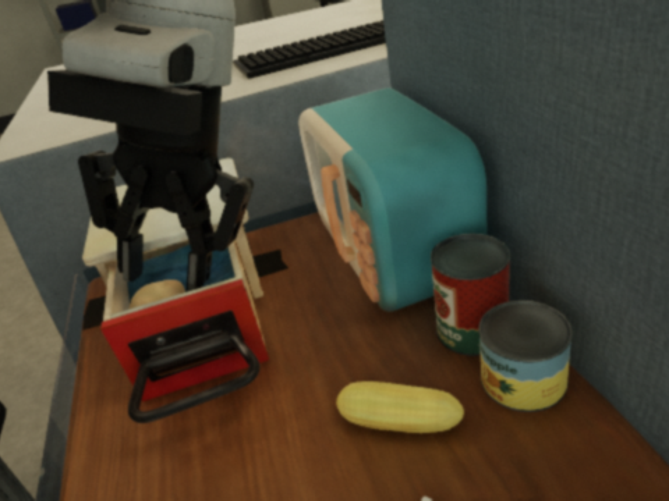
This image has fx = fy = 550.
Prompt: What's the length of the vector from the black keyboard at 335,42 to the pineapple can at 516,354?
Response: 0.884 m

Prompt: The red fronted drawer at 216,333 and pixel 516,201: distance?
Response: About 0.265 m, straight-line.

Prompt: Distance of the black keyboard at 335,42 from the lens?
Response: Roughly 1.104 m.

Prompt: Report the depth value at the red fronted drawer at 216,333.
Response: Roughly 0.454 m.

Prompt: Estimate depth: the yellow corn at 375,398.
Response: That's 0.392 m.

